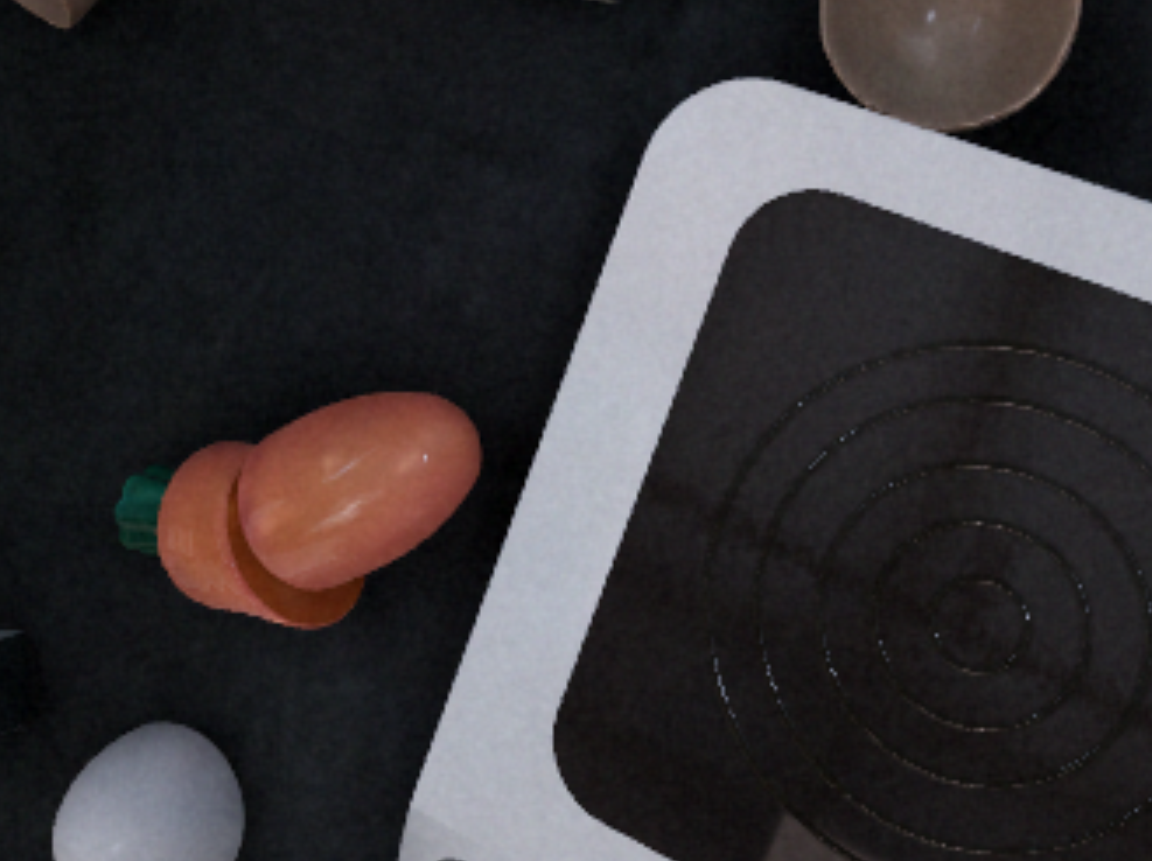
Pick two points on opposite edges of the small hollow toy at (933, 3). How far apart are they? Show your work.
Actual size ≈ 4.2 cm
Edges: (819, 3), (1081, 3)
Apparent size = 1081 − 819 = 262 px
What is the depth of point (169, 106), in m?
0.30
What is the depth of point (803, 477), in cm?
22.4
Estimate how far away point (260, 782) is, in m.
0.30
